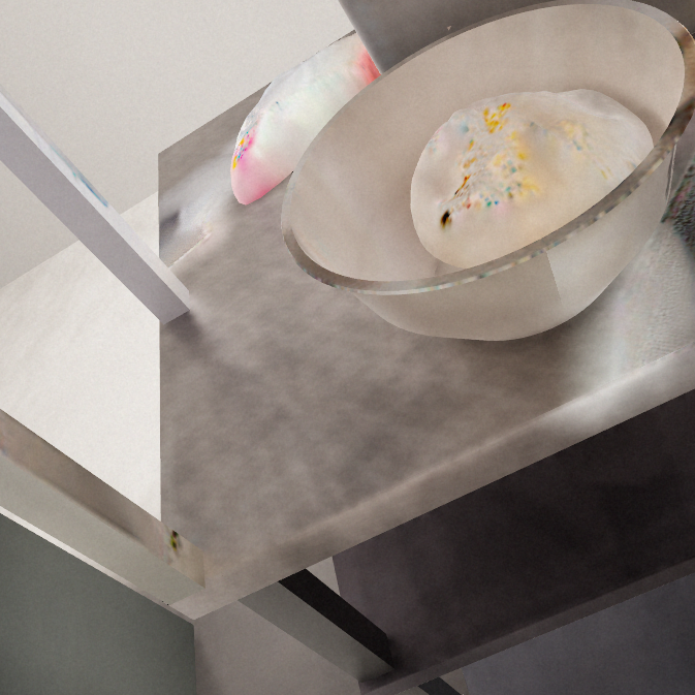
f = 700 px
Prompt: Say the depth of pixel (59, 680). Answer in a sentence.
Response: I'd estimate 111.0 centimeters.

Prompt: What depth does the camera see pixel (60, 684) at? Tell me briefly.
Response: 110.8 centimeters.

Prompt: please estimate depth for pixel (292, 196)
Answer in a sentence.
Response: That's 41.7 centimeters.

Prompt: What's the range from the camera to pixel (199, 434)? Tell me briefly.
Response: Estimated at 49.2 centimeters.

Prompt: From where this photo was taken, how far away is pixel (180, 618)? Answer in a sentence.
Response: Its depth is about 149.6 centimeters.

